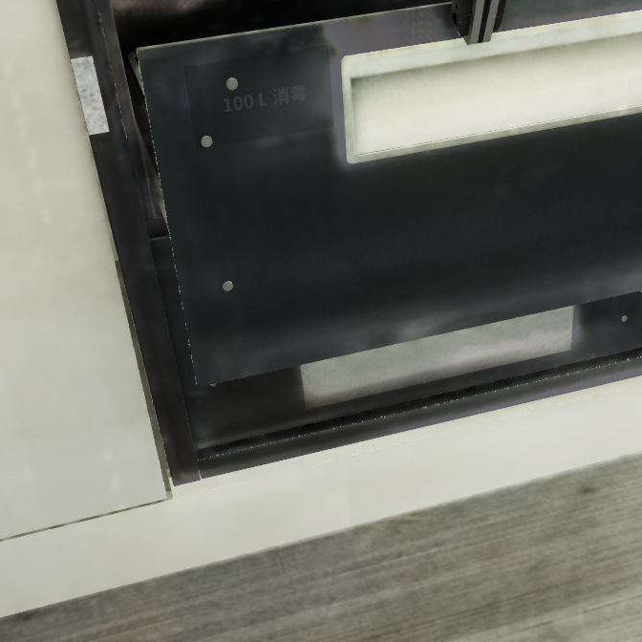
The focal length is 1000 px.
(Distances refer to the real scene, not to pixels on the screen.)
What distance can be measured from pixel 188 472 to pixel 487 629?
34.2 centimetres

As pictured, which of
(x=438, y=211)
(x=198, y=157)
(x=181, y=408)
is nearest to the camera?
(x=198, y=157)

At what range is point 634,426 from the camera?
1.177 m

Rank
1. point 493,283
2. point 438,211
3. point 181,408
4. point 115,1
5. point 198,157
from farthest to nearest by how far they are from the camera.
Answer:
point 115,1 > point 181,408 > point 493,283 > point 438,211 > point 198,157

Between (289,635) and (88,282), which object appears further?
(289,635)

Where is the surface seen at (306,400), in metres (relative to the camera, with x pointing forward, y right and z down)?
(1.026, -0.015, 0.082)

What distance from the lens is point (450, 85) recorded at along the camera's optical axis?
2.140 feet

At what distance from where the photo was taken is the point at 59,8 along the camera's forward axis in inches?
30.11

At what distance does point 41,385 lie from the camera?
93.2cm

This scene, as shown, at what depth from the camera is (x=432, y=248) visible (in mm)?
701

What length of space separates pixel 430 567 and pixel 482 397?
0.631ft

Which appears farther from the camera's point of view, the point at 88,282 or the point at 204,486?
the point at 204,486

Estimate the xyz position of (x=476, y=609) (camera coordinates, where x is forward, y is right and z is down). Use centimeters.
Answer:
(101.7, 16.0, 29.6)

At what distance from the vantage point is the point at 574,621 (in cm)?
99.3

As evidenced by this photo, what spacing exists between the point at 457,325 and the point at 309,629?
1.403ft

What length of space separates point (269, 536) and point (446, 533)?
197 millimetres

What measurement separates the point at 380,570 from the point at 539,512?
19.9 cm

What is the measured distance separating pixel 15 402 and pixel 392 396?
0.378 meters

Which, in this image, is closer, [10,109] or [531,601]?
[10,109]

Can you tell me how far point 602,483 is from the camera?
3.800 ft

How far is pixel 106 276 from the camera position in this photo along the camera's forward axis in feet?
2.933

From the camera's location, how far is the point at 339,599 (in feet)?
3.421

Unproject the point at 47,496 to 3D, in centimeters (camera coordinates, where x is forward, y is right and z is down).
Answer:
(99.7, -27.2, 17.4)
